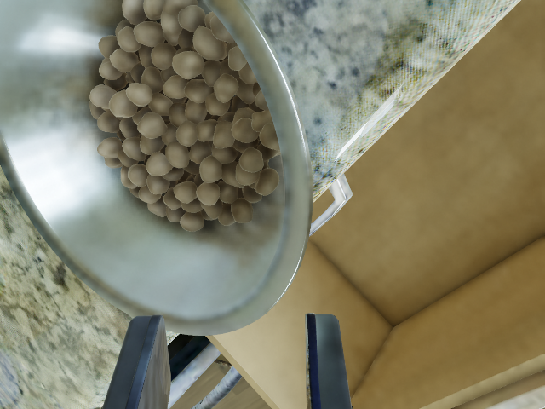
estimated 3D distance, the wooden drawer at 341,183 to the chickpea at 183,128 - 14.7 cm.
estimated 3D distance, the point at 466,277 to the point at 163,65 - 58.9 cm.
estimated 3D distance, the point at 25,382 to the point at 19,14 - 33.3 cm.
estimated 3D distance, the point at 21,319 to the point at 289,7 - 30.9 cm.
